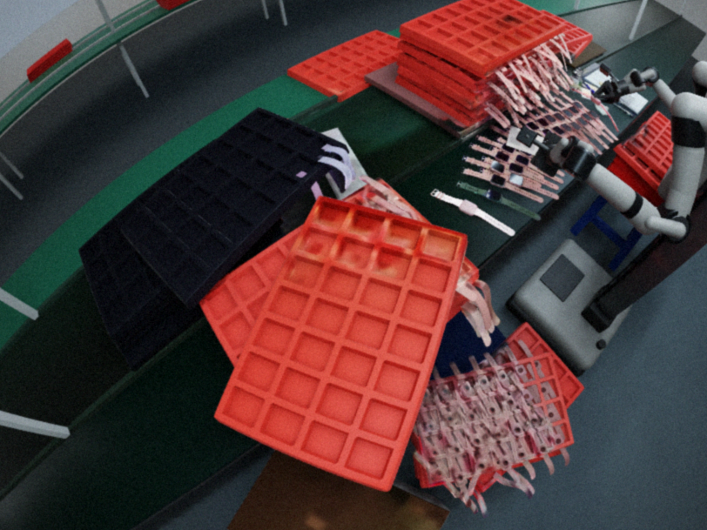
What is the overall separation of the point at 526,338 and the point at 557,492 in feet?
2.496

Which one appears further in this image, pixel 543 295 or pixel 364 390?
pixel 543 295

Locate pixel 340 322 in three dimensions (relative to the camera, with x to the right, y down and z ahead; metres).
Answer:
(-0.025, 0.105, 0.647)

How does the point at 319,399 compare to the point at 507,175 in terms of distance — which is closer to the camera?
the point at 319,399

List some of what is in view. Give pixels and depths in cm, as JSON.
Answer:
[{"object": "pink watch", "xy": [466, 208], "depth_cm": 89.8}, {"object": "empty red tray", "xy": [362, 316], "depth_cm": 64.8}]

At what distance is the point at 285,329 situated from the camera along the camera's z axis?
0.649m

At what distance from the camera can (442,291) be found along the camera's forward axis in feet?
2.151

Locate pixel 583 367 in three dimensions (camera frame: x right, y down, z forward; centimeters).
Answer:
(95.7, 41.9, 123.3)

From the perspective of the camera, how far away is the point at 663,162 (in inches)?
41.16

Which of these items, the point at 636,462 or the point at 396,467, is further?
the point at 636,462

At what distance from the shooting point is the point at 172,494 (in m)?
0.613

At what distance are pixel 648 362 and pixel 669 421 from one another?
344 millimetres

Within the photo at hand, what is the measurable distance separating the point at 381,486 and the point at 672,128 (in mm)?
907

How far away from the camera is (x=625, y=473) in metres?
1.110

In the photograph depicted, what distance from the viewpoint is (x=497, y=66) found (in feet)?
2.721

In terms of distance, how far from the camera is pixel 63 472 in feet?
2.054

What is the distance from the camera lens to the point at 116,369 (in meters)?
0.766

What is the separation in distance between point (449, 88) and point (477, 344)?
879mm
